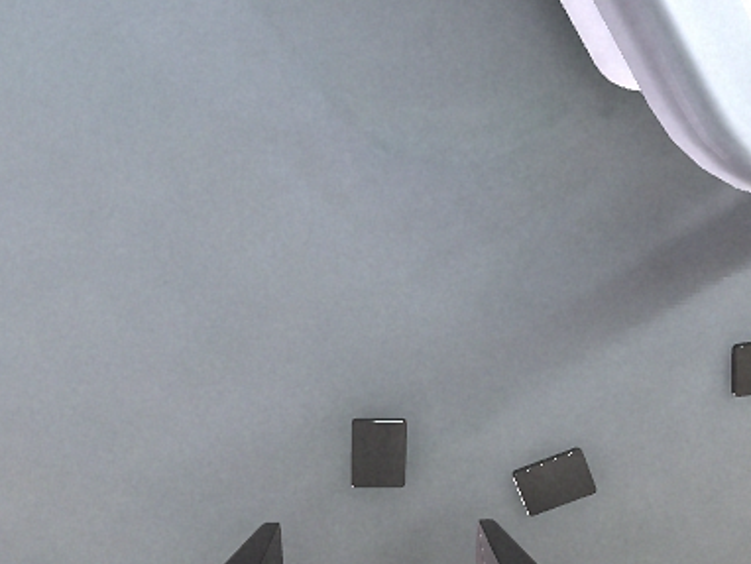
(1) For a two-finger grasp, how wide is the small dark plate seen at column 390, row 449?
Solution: 1.3 cm
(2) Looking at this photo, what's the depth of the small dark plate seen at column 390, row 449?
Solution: 13.4 cm
